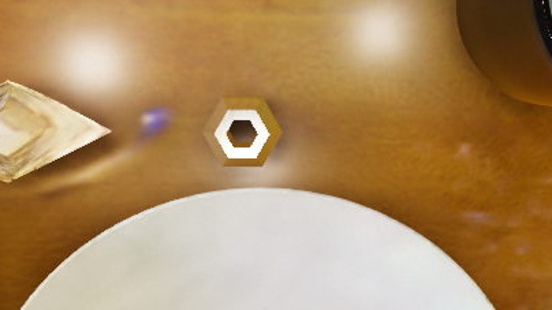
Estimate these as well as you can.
The real-world width of the hexagonal nut seen at 222,137 is close to 2.6 cm.
The distance from the camera to the hexagonal nut seen at 222,137 is 28.8 cm.
The camera depth at the angular faceted block seen at 36,135 is 29.8 cm.
